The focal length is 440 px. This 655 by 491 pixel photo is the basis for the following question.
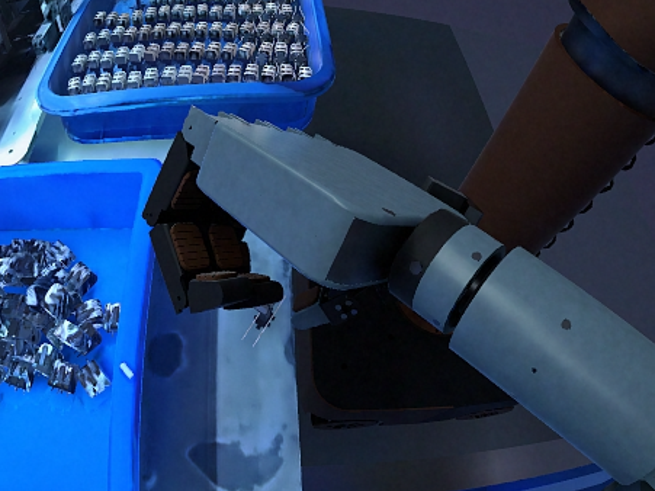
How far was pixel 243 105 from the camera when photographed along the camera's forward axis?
0.398 metres

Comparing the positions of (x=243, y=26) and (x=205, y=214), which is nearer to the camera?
(x=205, y=214)

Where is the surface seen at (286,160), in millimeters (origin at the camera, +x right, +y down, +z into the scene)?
(-14, -30, 156)

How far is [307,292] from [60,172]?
212 millimetres

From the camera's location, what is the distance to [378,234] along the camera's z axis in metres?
0.145

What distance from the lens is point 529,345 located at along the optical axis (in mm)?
131

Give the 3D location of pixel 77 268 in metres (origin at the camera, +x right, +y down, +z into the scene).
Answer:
(-0.203, 0.015, 0.322)

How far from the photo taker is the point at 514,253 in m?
0.148

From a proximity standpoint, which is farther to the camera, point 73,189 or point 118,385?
point 73,189

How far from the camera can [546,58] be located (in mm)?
400

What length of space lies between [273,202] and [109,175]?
8.35 inches

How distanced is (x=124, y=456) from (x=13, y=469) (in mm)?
138

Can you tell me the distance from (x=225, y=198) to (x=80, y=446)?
0.236 metres

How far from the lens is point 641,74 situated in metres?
0.318

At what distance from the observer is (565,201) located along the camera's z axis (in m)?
0.470

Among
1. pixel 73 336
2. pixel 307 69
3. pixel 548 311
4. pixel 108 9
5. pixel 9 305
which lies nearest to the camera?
pixel 548 311

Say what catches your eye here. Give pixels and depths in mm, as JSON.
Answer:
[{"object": "small dark block", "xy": [77, 272], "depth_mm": 320}]

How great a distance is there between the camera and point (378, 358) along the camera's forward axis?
2.593ft
